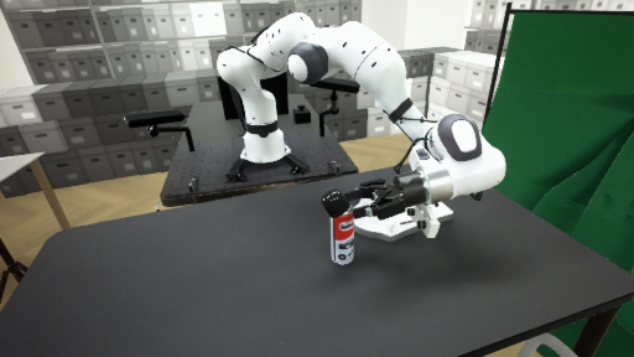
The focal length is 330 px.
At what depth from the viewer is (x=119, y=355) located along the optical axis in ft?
1.983

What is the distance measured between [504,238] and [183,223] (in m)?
0.860

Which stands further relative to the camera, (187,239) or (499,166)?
(187,239)

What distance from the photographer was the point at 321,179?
118.1 centimetres

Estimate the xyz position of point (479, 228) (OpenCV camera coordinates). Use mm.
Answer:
(428, 132, 880)

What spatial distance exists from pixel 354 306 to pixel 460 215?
1.458 ft

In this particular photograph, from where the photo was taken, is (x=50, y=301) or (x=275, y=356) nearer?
(x=275, y=356)

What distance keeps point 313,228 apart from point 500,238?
0.476m

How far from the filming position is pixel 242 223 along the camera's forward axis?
945 mm

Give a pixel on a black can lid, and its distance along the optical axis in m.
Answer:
(332, 196), 0.704 m

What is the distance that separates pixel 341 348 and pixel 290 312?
0.412ft

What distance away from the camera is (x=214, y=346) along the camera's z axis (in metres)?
0.612

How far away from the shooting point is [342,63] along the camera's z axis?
79.5 centimetres

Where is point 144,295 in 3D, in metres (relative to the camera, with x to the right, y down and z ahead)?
(-0.375, 0.254, 0.726)

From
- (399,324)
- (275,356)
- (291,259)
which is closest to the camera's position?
(275,356)

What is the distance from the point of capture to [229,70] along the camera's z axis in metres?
1.022

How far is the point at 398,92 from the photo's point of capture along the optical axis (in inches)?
31.28

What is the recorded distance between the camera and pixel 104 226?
0.963 meters
